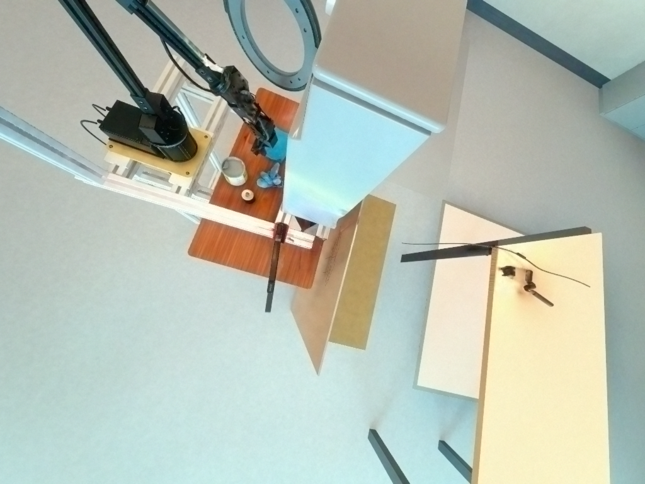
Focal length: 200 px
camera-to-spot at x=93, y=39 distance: 29.6 cm.
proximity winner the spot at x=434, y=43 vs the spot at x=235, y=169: The spot at x=434, y=43.
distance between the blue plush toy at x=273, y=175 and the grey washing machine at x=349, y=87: 46.5 cm.
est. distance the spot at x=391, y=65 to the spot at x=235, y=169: 50.4 cm.
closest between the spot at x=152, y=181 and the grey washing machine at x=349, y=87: The grey washing machine at x=349, y=87.
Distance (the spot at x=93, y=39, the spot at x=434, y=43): 46.8 cm.
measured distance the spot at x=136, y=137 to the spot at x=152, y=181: 13.7 cm.
